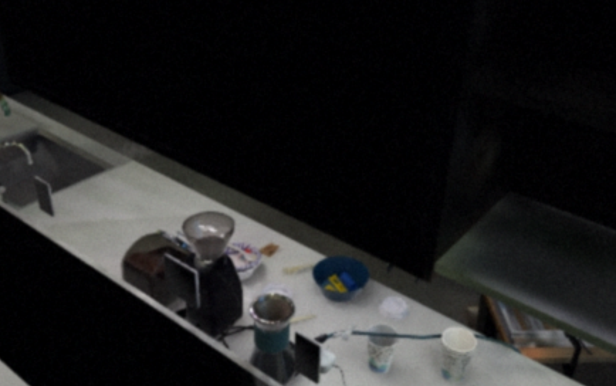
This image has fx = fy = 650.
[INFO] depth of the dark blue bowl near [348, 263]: 2.1 metres.
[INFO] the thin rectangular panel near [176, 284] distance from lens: 1.7 metres.
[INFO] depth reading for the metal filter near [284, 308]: 1.6 metres.
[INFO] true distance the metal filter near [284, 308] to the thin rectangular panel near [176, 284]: 0.3 metres.
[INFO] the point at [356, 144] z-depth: 1.1 metres.
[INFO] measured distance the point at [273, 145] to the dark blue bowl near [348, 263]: 0.9 metres.
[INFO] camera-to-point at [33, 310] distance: 2.4 metres.
